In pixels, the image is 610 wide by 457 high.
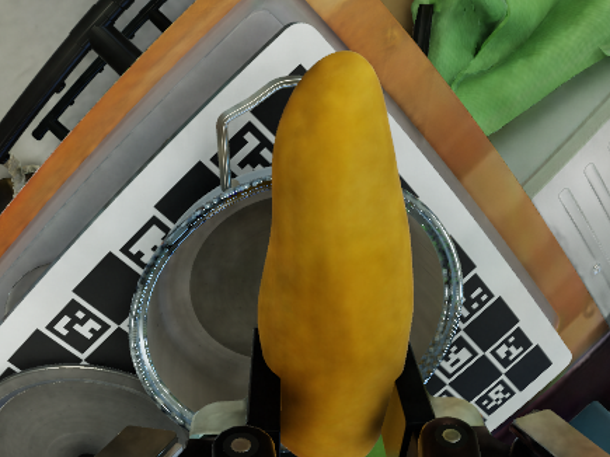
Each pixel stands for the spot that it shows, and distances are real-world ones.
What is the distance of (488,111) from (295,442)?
0.722 ft

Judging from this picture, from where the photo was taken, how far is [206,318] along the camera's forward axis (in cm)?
18.0

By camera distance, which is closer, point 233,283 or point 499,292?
point 233,283

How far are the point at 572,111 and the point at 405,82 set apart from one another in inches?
4.60

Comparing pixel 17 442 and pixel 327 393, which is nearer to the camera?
pixel 327 393

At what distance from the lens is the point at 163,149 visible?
0.153 metres

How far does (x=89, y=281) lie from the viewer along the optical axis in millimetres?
165

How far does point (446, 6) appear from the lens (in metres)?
0.268

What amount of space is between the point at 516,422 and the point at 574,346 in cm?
22.2

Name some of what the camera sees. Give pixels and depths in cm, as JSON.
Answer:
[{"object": "black bar handle", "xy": [51, 124], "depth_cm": 54.5}, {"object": "green cloth", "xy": [502, 45], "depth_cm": 29.2}, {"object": "orange carrot", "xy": [330, 397], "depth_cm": 11.6}]

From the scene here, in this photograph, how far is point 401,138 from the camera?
168mm

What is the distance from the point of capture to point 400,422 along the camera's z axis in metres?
0.115

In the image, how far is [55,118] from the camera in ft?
1.789

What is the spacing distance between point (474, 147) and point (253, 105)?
0.130 metres

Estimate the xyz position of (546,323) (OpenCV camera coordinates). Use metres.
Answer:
(0.104, 0.041, 0.221)

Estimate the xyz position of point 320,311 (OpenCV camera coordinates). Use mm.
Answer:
(3, 16, 108)

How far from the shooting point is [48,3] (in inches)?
25.55

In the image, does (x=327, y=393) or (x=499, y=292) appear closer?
(x=327, y=393)
